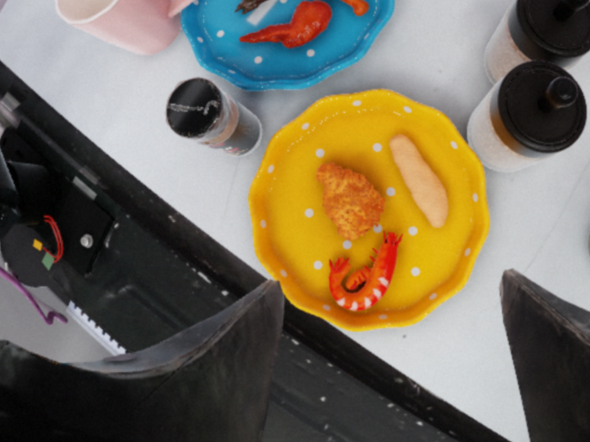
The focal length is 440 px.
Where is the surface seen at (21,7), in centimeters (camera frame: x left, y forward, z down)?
(36.0, 45.4, -27.2)

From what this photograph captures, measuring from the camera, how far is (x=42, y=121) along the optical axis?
0.448m

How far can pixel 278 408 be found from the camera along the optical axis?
383 millimetres

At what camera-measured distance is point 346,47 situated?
0.360 m

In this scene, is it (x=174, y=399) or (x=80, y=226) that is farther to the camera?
(x=80, y=226)

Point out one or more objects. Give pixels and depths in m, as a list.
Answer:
- small spice jar (245, 138): 0.348 m
- pink cup (125, 15): 0.316 m

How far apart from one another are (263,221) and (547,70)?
24.5cm

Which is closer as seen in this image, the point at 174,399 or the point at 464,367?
the point at 174,399

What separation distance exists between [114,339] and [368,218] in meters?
0.284

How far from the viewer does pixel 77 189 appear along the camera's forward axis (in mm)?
417

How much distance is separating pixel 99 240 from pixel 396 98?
30.6 centimetres

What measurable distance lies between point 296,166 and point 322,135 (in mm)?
33

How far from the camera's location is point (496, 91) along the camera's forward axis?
0.822ft

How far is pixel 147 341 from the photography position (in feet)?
1.346

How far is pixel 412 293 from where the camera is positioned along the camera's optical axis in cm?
35.0

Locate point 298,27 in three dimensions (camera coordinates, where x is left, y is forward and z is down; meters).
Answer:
(0.001, 0.354, -0.164)

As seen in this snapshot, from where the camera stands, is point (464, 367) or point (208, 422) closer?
point (208, 422)

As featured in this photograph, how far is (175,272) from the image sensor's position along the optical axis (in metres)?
0.401
